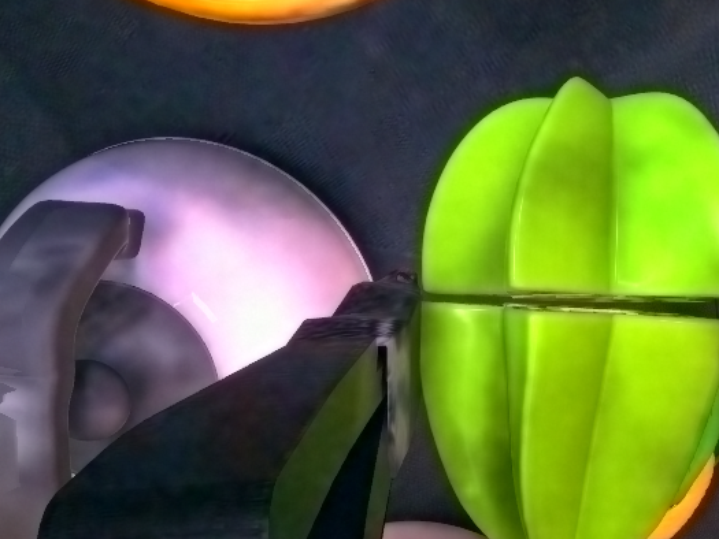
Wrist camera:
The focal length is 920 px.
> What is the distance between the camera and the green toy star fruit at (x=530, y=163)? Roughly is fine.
about 12 cm
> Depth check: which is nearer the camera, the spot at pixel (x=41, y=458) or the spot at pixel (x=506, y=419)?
the spot at pixel (x=506, y=419)
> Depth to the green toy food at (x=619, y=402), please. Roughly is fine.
about 13 cm
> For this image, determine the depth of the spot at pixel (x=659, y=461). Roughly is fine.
about 13 cm
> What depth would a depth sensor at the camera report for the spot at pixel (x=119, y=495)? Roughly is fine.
about 8 cm
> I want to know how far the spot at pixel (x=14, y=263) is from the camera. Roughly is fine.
about 22 cm
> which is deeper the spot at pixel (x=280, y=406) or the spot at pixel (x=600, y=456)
the spot at pixel (x=600, y=456)
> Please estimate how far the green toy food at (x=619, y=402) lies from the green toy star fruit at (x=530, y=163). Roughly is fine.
about 4 cm
